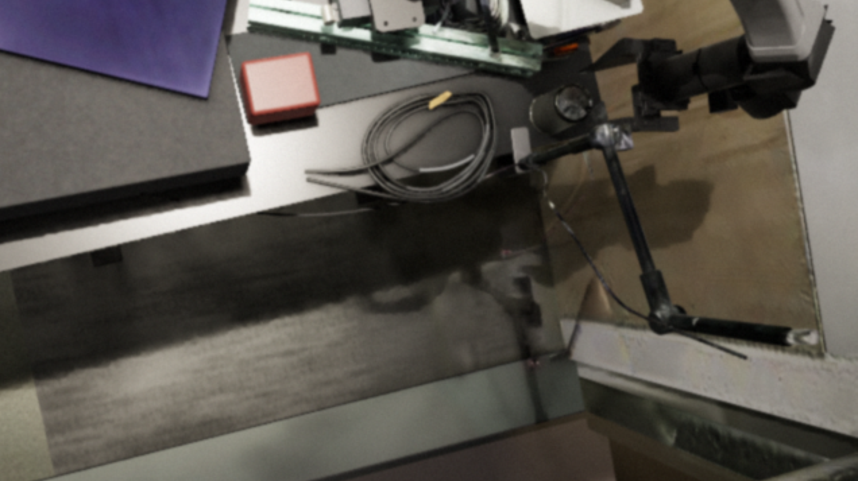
What's the camera's distance to the cable coil at (462, 97)? Round it. Approx. 100 centimeters.
Ignore everything else; how wide is the red box at (279, 81)? Round it. Approx. 10 centimeters.
What depth would a depth sensor at the camera report for the red box at (279, 81)? Round it. Approx. 88 centimeters.
